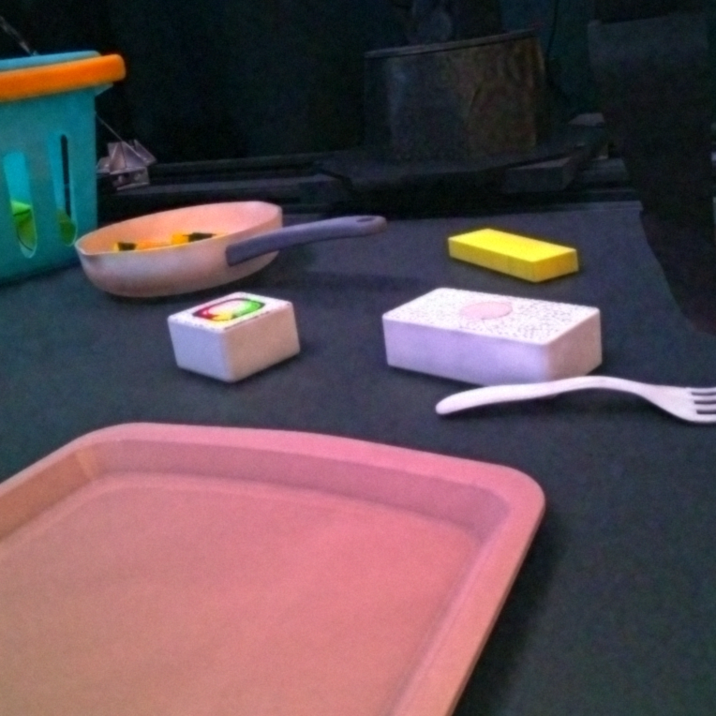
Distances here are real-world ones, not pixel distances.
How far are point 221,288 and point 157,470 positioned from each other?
0.715 ft

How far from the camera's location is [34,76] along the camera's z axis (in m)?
0.48

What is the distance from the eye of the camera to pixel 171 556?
20.8 cm

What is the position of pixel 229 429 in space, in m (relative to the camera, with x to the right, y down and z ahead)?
(-0.039, 0.022, 0.254)

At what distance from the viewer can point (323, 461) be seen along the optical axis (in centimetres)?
22.9

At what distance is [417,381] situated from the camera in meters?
0.30

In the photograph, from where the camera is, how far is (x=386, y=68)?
1.825ft

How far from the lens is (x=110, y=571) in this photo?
8.08 inches

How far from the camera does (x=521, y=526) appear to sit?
184 millimetres

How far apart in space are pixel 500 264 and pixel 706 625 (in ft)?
0.86

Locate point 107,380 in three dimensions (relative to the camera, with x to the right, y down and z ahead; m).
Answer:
(-0.103, 0.009, 0.341)

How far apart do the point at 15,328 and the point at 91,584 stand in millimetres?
268

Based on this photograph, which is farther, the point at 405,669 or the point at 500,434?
the point at 500,434

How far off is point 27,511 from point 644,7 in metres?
0.20

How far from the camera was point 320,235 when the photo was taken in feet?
1.28

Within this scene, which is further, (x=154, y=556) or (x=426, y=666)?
(x=154, y=556)

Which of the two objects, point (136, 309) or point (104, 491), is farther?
point (136, 309)

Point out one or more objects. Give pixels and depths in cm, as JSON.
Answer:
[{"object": "white fork", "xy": [681, 397], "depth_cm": 25.0}, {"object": "yellow block", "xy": [496, 246], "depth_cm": 41.8}, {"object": "small white block", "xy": [234, 331], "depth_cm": 31.2}]
